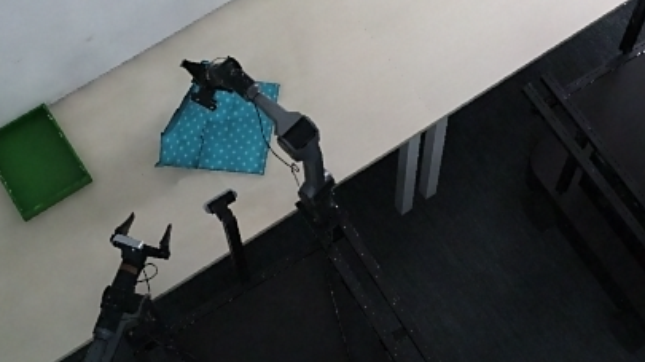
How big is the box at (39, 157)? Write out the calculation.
Actual span ~ 22.3 cm
Endpoints: (1, 181), (68, 141)
Span in pixels = sqrt((68 - 1)**2 + (181 - 141)**2) = 78 px
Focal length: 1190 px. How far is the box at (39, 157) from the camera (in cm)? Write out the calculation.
Depth = focal length * actual span / span in pixels = 1190 * 22.3 / 78 = 340.2 cm
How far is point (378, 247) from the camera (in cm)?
416.8
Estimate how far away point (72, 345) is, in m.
3.270
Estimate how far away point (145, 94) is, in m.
3.639
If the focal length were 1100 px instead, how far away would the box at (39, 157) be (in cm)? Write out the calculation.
Depth = focal length * actual span / span in pixels = 1100 * 22.3 / 78 = 314.5 cm
